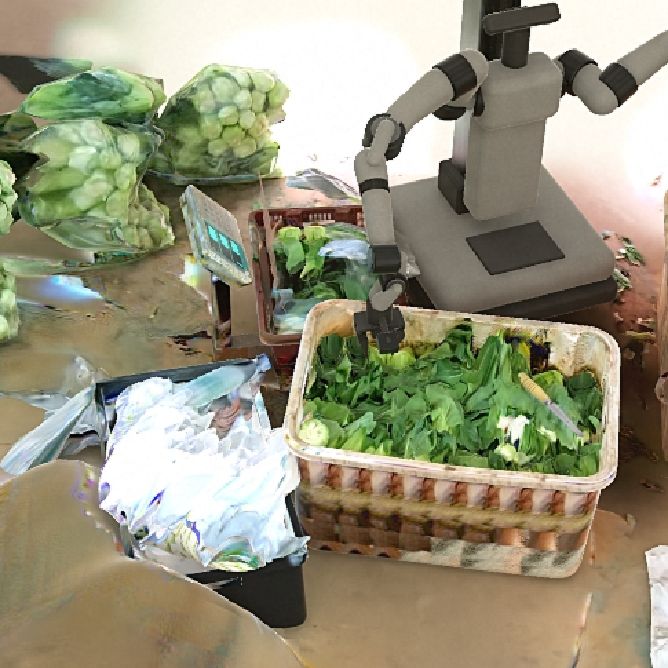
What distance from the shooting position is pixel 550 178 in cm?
418.2

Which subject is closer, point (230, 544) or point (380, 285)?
point (230, 544)

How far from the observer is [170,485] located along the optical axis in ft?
10.910

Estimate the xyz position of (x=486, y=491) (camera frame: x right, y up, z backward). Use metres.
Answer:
(0.307, -0.315, -3.281)

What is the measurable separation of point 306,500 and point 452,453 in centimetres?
31.9

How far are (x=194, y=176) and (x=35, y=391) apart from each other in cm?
83.9

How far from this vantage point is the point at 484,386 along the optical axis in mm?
3528

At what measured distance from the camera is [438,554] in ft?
11.291

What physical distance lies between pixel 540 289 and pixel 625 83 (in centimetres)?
53.8

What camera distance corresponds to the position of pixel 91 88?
3.993 meters

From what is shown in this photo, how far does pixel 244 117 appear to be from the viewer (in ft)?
13.935

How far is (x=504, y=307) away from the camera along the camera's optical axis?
393.0 centimetres

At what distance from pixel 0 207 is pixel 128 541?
95.6cm

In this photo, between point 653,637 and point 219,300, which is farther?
point 219,300

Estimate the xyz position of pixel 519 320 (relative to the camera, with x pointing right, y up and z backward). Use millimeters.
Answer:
(405, 30, -3565)

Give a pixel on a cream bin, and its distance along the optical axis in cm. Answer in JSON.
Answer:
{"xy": [495, 503], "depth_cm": 330.3}

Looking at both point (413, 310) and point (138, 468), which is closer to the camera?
point (138, 468)

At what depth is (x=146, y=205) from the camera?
4.190 meters
